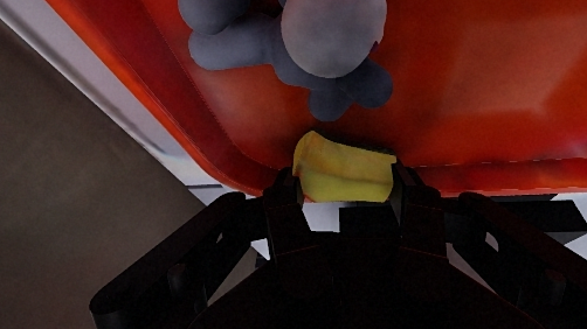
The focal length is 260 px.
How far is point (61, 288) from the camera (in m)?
0.127
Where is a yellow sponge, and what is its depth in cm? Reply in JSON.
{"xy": [323, 175], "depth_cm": 13.0}
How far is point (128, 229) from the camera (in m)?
0.166
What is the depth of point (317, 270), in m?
0.062
